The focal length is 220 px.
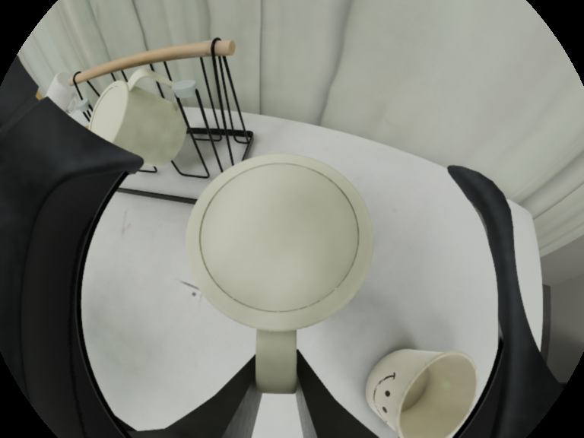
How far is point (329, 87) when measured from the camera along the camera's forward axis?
0.28m

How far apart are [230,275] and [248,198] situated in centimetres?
3.4

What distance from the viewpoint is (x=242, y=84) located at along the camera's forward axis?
0.30m

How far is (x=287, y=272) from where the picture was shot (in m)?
0.08

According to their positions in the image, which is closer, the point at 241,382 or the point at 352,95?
the point at 241,382

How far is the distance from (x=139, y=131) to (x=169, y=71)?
231 mm

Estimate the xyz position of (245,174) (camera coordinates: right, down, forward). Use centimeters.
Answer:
(-2.2, -2.1, 10.1)

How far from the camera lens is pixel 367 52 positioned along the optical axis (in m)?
0.21

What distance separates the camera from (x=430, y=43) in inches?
6.69

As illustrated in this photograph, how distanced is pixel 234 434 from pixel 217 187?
9.9 centimetres

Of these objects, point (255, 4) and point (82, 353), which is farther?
point (255, 4)

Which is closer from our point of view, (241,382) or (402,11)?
(241,382)

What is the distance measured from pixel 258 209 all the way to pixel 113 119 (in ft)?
0.62

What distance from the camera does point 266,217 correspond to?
0.09 metres

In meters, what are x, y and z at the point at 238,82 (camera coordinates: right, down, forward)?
(-0.086, -0.219, 0.301)

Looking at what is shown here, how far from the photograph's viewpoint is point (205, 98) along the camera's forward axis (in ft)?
1.14

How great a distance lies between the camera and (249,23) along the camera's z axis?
20.9cm

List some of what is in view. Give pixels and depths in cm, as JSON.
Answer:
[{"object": "cream mug", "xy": [287, 273], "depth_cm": 8.2}, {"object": "black wire cup rack", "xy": [190, 49], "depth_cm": 13.5}, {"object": "cream cup", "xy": [440, 397], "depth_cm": 14.5}]
